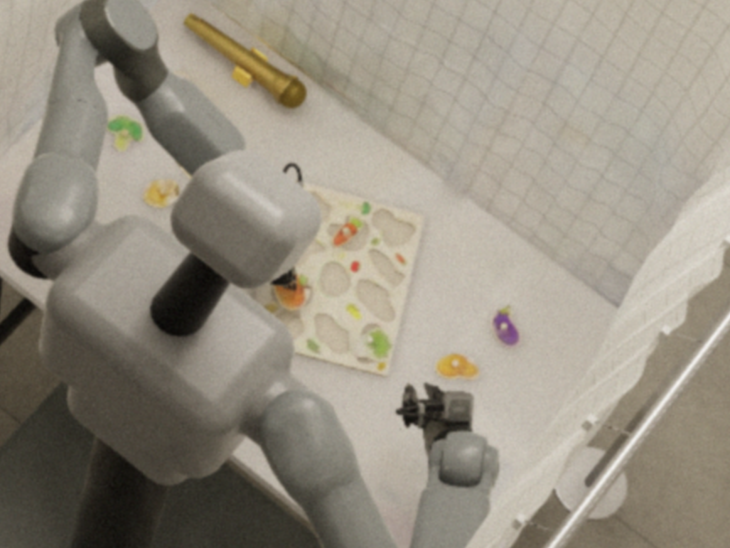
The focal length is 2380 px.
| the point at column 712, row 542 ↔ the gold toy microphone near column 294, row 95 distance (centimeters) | 132 |
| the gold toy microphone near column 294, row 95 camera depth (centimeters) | 391 |
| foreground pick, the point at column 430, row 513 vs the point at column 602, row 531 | point at column 430, row 513 |
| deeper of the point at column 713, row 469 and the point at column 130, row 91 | point at column 713, row 469 |
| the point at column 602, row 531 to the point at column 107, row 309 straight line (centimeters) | 174 |
